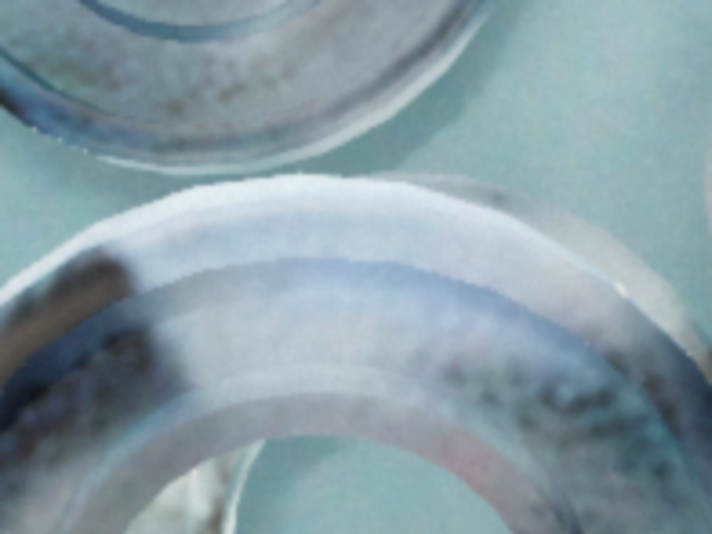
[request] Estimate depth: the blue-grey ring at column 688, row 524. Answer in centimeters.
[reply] 13.7
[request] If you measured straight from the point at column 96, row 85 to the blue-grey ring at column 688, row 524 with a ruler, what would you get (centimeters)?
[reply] 7.1
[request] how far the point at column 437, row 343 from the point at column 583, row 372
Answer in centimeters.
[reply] 0.7
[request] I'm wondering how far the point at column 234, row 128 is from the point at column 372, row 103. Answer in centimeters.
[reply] 1.0
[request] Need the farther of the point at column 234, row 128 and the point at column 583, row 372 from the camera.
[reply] point at column 234, row 128
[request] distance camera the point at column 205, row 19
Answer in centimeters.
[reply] 19.1
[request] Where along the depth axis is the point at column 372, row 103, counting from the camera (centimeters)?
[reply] 18.7
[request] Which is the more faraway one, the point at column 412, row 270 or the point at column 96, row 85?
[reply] point at column 96, row 85
